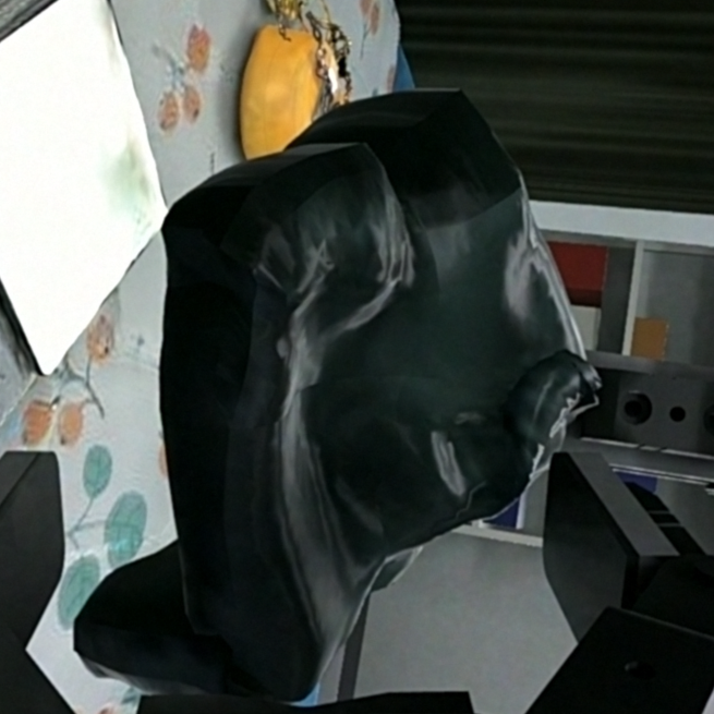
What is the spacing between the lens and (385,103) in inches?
6.93

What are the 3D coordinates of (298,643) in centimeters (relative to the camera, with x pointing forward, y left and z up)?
(15.4, 1.0, -4.7)

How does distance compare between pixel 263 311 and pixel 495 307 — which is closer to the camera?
pixel 263 311

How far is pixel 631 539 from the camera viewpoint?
0.12m

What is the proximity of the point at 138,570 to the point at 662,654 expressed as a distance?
0.12 meters

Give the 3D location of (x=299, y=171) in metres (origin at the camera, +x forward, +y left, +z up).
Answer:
(0.138, 0.008, 0.027)

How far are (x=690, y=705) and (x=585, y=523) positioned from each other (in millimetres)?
55

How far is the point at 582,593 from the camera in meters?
0.13

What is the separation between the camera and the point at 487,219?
164 mm

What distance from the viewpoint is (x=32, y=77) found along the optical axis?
281mm

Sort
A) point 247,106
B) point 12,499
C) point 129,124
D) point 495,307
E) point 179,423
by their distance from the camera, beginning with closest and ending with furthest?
point 12,499 < point 179,423 < point 495,307 < point 129,124 < point 247,106

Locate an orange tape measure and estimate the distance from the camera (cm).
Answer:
(273, 80), 44.5 cm

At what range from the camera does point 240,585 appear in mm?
151

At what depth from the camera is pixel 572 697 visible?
7.8 centimetres

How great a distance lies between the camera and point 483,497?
0.614ft

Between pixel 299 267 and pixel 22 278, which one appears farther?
pixel 22 278

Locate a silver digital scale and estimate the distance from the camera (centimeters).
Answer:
[47, 201], 29.5 centimeters

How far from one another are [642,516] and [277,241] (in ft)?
0.20

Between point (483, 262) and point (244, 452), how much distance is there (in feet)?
0.18
